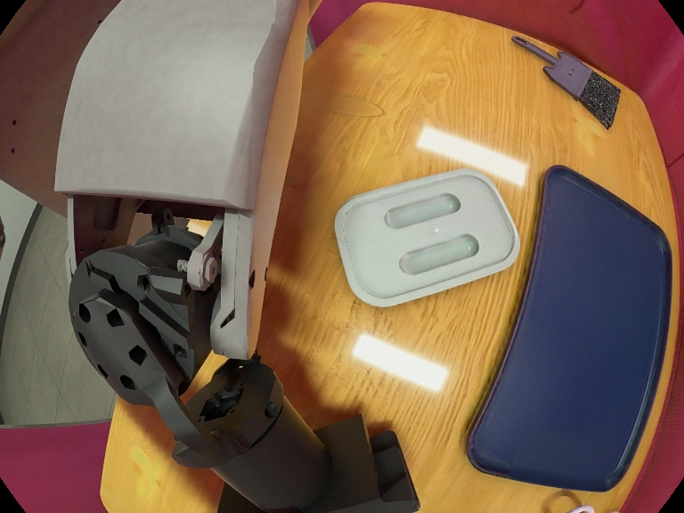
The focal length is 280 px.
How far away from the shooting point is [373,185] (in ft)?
0.854

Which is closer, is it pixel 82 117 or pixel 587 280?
pixel 82 117

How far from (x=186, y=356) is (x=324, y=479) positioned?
0.326ft

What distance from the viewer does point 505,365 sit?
0.612ft

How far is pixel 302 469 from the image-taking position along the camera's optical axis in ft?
0.347

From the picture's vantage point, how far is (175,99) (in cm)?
6.5

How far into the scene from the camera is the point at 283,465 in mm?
100

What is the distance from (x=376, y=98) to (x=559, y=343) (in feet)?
1.065

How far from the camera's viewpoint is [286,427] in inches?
4.30

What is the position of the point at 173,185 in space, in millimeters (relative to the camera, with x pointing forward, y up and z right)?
(70, 21, -50)

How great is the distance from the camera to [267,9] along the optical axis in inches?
2.49

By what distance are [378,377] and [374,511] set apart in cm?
11.1

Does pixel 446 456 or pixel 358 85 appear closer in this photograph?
pixel 446 456

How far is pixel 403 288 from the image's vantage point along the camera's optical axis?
0.216 m

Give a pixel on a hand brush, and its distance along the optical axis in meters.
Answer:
(570, 69), 0.275 meters

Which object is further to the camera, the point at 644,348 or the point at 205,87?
the point at 644,348

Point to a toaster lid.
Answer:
(386, 244)

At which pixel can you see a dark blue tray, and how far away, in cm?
[545, 382], 17.8 cm

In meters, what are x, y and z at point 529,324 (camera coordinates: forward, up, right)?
(0.196, -0.058, 0.159)

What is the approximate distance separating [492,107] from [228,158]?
1.091ft
